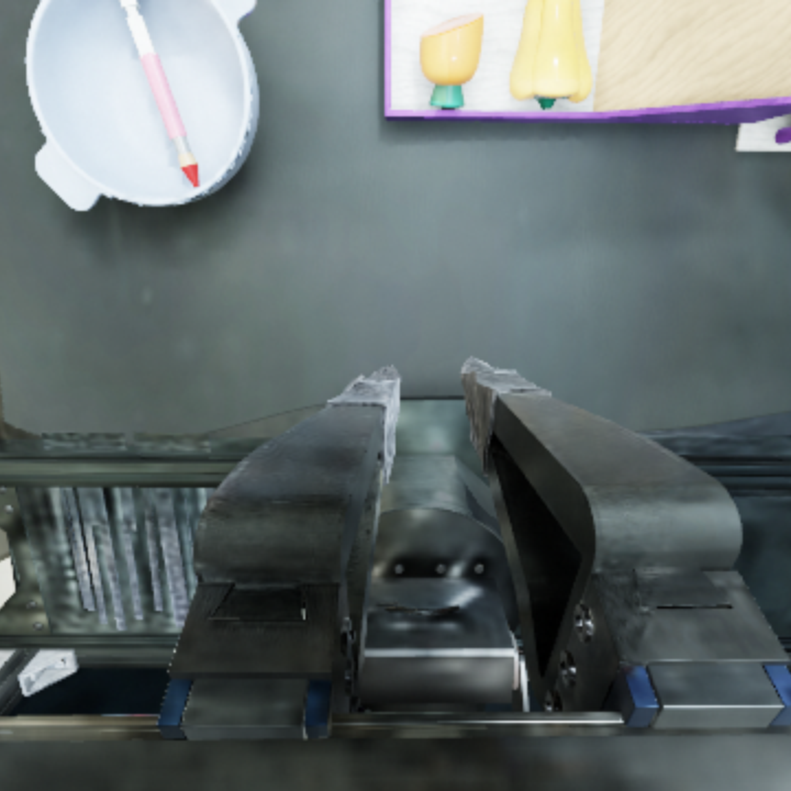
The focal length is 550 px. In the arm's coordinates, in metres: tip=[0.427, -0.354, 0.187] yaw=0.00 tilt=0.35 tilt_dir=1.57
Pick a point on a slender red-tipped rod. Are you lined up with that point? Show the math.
Slender red-tipped rod: pixel (174, 117)
Where the gripper would land: (410, 278)
Offset right in the picture ≈ -0.136 m
Offset up in the picture ≈ 0.096 m
Picture right, in the arm's axes = (cos(yaw), sin(yaw)) = (cos(0.00), sin(0.00)) = (1.000, 0.000)
Picture up, in the arm's axes = (-sin(yaw), cos(yaw)) = (0.000, 1.000)
Move = offset right · picture right + offset up · picture up = -0.136 · (1.000, 0.000) + 0.096 · (0.000, 1.000) = (-0.136, 0.096) m
Target = tip + move = (0.427, -0.354) + (-0.136, 0.096) = (0.291, -0.258) m
Distance to move = √((-0.136)² + 0.096²) = 0.166 m
Lined up (within 0.02 m)? 0.166 ≥ 0.02, so no
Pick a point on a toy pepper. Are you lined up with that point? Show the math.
Toy pepper: pixel (565, 62)
Where the gripper would land: (410, 278)
Offset right in the picture ≈ 0.088 m
Offset up in the picture ≈ 0.123 m
Picture right, in the arm's axes = (cos(yaw), sin(yaw)) = (cos(0.00), sin(0.00)) = (1.000, 0.000)
Picture up, in the arm's axes = (-sin(yaw), cos(yaw)) = (0.000, 1.000)
Move = offset right · picture right + offset up · picture up = 0.088 · (1.000, 0.000) + 0.123 · (0.000, 1.000) = (0.088, 0.123) m
Target = tip + move = (0.427, -0.354) + (0.088, 0.123) = (0.515, -0.231) m
Distance to move = √(0.088² + 0.123²) = 0.151 m
Lined up (within 0.02 m)? 0.151 ≥ 0.02, so no
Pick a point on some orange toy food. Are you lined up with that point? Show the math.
Orange toy food: pixel (455, 45)
Where the gripper would land: (410, 278)
Offset right in the picture ≈ 0.024 m
Offset up in the picture ≈ 0.129 m
Picture right, in the arm's axes = (cos(yaw), sin(yaw)) = (cos(0.00), sin(0.00)) = (1.000, 0.000)
Picture up, in the arm's axes = (-sin(yaw), cos(yaw)) = (0.000, 1.000)
Move = offset right · picture right + offset up · picture up = 0.024 · (1.000, 0.000) + 0.129 · (0.000, 1.000) = (0.024, 0.129) m
Target = tip + move = (0.427, -0.354) + (0.024, 0.129) = (0.451, -0.225) m
Distance to move = √(0.024² + 0.129²) = 0.131 m
Lined up (within 0.02 m)? 0.131 ≥ 0.02, so no
